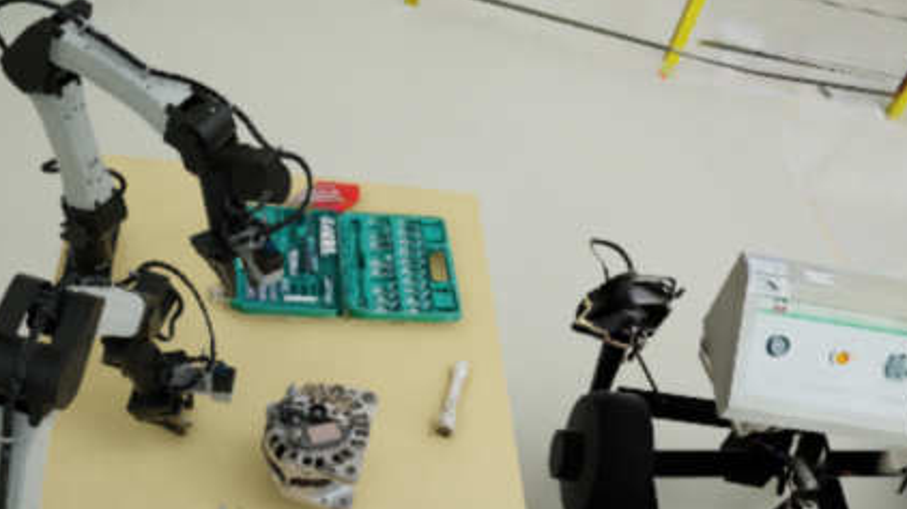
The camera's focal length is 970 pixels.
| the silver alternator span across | 0.5 ft |
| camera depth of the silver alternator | 4.3 ft |
